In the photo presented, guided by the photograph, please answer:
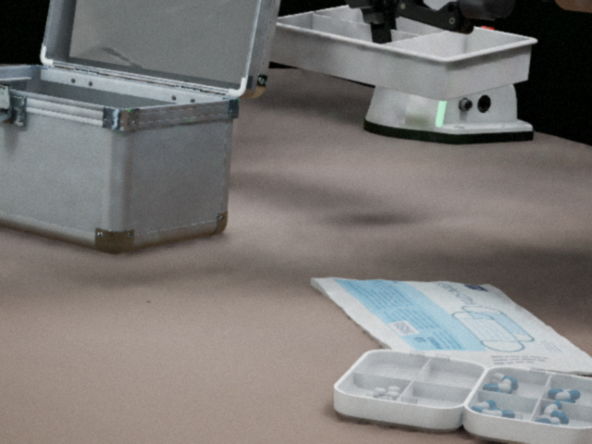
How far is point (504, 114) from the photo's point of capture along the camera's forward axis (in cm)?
226.0

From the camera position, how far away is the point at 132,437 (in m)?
0.97

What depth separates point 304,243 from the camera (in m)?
1.52

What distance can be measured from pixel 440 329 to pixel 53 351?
0.896 ft

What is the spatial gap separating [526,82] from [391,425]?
55.16 inches

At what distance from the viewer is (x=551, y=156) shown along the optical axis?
84.30 inches

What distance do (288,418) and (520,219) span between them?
0.73 m

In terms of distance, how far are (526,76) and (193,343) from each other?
1.911ft

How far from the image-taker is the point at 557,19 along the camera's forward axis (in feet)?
7.59

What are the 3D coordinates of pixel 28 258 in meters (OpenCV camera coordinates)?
(-0.216, 0.029, 1.390)

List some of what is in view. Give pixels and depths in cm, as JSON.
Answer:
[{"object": "open white pill box", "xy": [455, 388], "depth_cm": 105.7}]

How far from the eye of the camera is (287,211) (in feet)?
5.46

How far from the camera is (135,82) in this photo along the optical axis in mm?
1580

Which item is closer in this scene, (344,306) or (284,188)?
(344,306)

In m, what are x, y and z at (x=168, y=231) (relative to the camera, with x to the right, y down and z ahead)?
(-0.108, 0.008, 1.466)

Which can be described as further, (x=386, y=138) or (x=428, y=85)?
(x=386, y=138)

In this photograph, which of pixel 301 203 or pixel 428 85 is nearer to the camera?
pixel 428 85

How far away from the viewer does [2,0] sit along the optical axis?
2.92 metres
